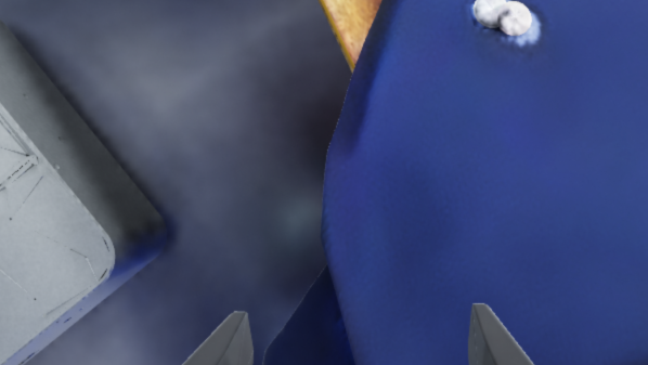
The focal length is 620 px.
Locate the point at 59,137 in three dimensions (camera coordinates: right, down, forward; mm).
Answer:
(-381, -68, 940)

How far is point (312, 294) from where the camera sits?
0.35 m

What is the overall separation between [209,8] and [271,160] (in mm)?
279

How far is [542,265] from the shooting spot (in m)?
0.26

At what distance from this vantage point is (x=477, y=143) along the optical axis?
0.26 metres

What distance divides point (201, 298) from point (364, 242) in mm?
865

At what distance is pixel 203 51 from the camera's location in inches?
42.07

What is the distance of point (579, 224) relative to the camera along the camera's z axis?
25.2cm

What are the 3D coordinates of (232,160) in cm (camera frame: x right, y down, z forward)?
(-15.4, -3.8, 107.7)

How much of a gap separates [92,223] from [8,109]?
7.50 inches

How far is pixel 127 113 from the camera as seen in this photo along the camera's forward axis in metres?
1.09

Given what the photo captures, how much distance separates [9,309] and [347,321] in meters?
0.74

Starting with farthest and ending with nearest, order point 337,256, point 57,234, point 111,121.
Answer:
point 111,121 > point 57,234 > point 337,256

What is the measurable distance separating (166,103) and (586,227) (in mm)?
926

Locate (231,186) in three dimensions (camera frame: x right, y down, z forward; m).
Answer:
(-0.156, 0.006, 1.081)

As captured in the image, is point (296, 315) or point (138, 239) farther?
point (138, 239)

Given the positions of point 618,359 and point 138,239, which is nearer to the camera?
point 618,359

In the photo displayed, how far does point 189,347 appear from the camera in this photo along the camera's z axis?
3.650 ft

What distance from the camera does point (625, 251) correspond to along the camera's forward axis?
9.85 inches

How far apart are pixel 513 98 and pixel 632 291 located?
3.78 inches

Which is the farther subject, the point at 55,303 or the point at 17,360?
the point at 17,360

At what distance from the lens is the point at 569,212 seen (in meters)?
0.25

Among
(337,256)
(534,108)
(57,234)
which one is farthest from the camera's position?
(57,234)
